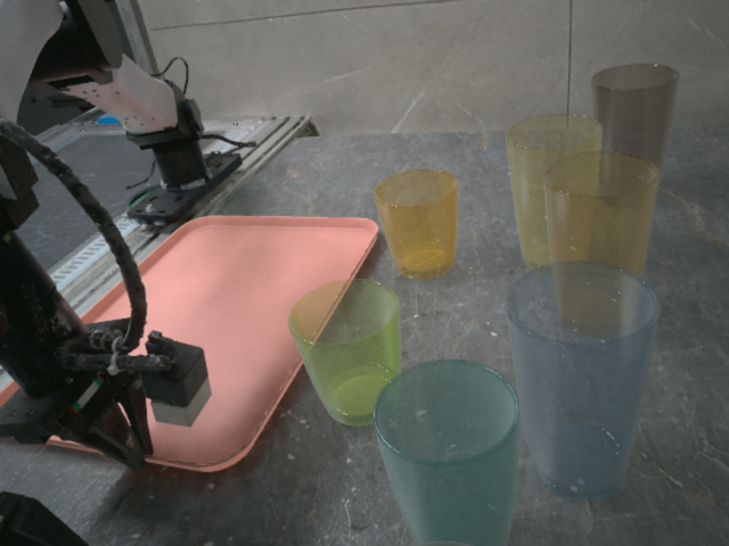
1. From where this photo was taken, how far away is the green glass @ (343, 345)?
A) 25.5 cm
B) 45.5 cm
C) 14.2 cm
B) 45.5 cm
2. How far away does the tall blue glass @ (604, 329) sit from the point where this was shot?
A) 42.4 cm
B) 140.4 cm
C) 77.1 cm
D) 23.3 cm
A) 42.4 cm
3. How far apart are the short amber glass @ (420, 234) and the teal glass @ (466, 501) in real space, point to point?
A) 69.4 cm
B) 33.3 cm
B) 33.3 cm
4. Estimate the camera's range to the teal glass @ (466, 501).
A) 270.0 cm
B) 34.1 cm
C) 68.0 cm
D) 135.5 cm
B) 34.1 cm
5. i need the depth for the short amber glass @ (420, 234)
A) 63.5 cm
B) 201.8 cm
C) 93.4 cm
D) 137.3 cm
A) 63.5 cm
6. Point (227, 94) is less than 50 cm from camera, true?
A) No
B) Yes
A) No
